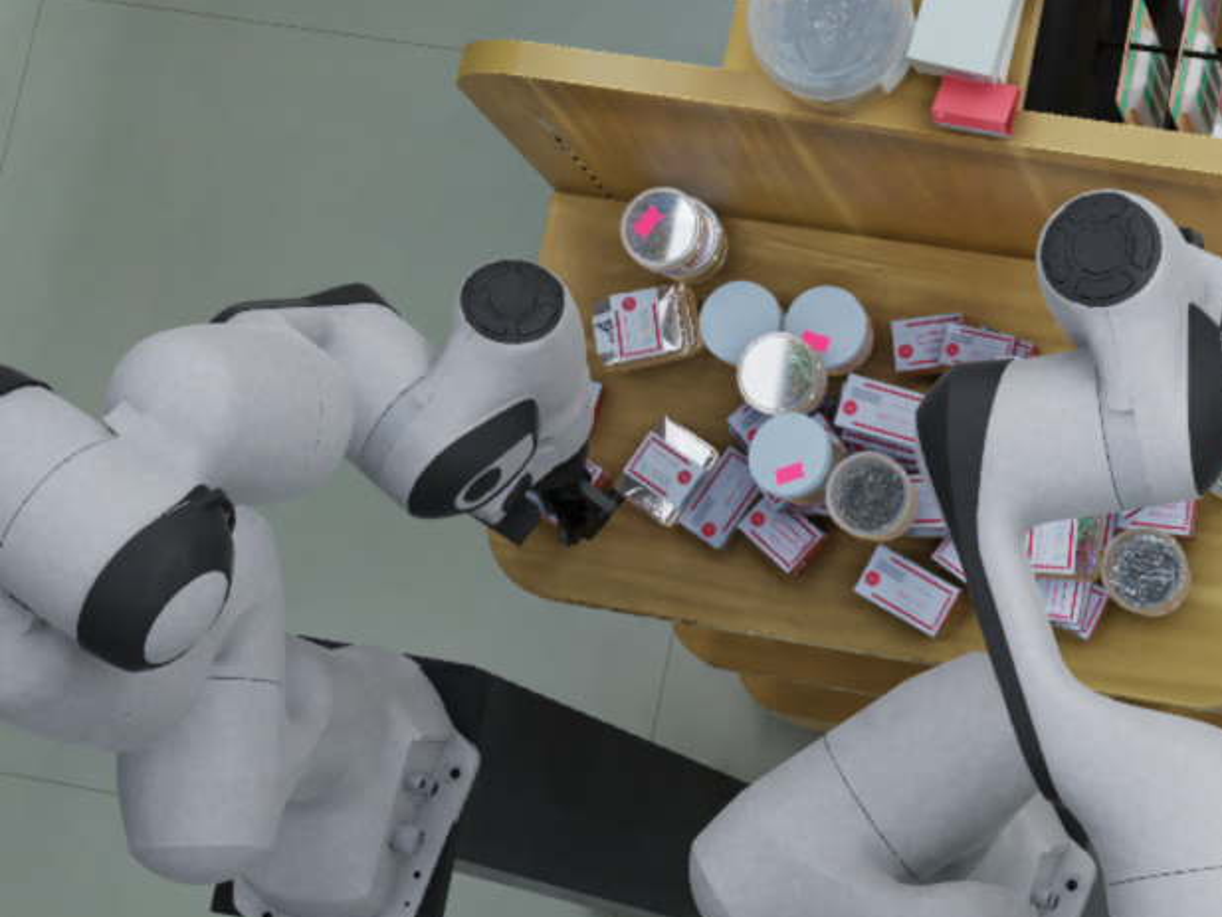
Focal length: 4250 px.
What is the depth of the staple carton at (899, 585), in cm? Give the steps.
Actual span ≈ 7.0 cm
Edges: (866, 566), (950, 615)
Span in pixels = √((950 - 866)² + (615 - 566)²) = 97 px
Depth = focal length · actual span / span in pixels = 4250 · 7.0 / 97 = 306.7 cm
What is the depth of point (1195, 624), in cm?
302.0
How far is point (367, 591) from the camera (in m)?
4.16
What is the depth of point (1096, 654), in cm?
303.2
